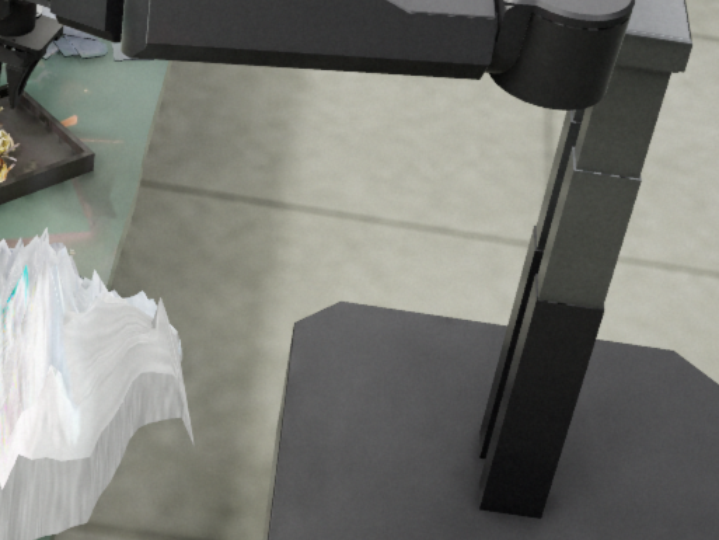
<question>What is the direct line distance between the small black tray at (32, 124) and the spot at pixel (69, 31)? Round it. Say it as you would aloud.</question>
<answer>twenty centimetres</answer>
<question>how far past the spot at pixel (587, 76) is the spot at pixel (49, 90), depth-wise
Round it. Say it as you would aloud.</question>
<answer>thirty-five centimetres</answer>
<question>Estimate the camera's range to the small black tray at (32, 124). Round it. Say it as you would aloud.</question>
<answer>two hundred four centimetres</answer>
<question>From this vantage point, how far off is the spot at pixel (275, 169)? Round it. Say it as you would aloud.</question>
<answer>three hundred thirty-two centimetres</answer>
<question>Estimate the real-world distance between the spot at pixel (275, 169) and the spot at pixel (238, 194). Round it. Say it as you would aloud.</question>
<answer>eleven centimetres</answer>
